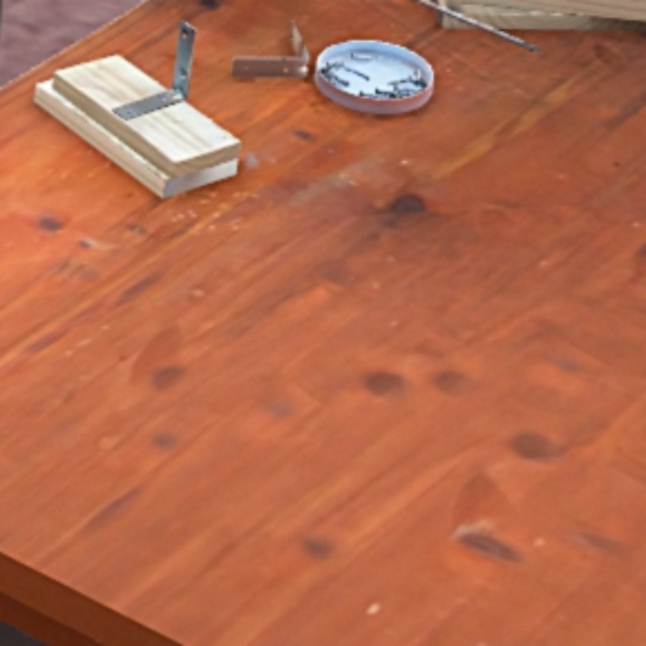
What's the camera's distance to the spot at [32, 119]?
Answer: 3.03 m
Is the spot at [501, 162] less than 5 m away from where the picture was taken? Answer yes or no.
Answer: Yes
Could you tell me how far apart the spot at [251, 255] and the small wooden board @ [50, 99] really are?
Answer: 0.24 m
Let me know whether the small wooden board @ [50, 99] is farther from the camera than 6 m. Answer yes or no.
Answer: No
What's the z-distance of the spot at [624, 495] from the camera?
Answer: 2.70 m
Determine the distance from the spot at [32, 119] to the spot at [240, 327].
Answer: 0.31 m
